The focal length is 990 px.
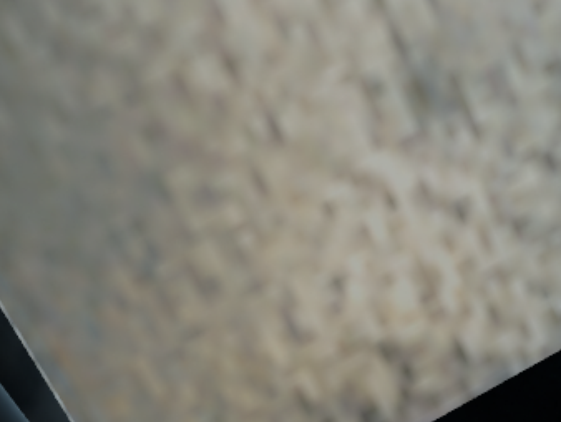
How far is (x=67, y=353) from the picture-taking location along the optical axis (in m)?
0.070

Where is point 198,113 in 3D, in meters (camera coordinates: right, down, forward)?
(-0.006, -0.007, 0.067)

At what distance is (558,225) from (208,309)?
2.7 cm

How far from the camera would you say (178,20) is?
0.066m

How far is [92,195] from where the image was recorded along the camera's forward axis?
6.8 cm

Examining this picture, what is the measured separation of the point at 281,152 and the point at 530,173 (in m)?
0.019

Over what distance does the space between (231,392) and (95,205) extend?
17mm

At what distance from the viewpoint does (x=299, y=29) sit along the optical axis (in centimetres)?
6.7

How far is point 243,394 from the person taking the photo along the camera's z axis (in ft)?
0.237

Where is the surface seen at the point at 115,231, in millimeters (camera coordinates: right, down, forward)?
(-11, 1, 68)

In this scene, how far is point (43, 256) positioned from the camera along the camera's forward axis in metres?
0.068

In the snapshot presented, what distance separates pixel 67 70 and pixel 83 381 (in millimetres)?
21

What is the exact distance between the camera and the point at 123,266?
0.069 metres

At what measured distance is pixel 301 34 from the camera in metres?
0.067

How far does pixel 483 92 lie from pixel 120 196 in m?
0.027

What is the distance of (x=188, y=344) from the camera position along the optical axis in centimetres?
7.1

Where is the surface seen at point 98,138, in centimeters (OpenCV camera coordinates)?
(-1.2, -0.5, 6.7)
